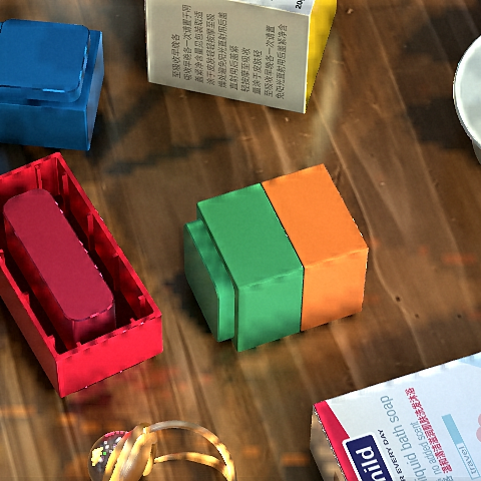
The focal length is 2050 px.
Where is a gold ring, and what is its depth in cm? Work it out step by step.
Pixel: (107, 463)
Endpoints: (90, 450), (228, 450)
Size in the image = 228 - 90 = 138 px
Real size ≈ 3.6 cm
Distance from the camera = focal length × real size / size in the image = 2050 × 3.6 / 138 = 53.5 cm
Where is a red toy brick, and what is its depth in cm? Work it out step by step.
Pixel: (64, 315)
Endpoints: (4, 173), (120, 371)
Size in the image = √((120 - 4)² + (371 - 173)²) = 229 px
Real size ≈ 6.7 cm
Distance from the camera = focal length × real size / size in the image = 2050 × 6.7 / 229 = 60.0 cm
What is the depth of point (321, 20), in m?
0.617
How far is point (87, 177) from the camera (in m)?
0.608
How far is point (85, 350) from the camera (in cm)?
54.6
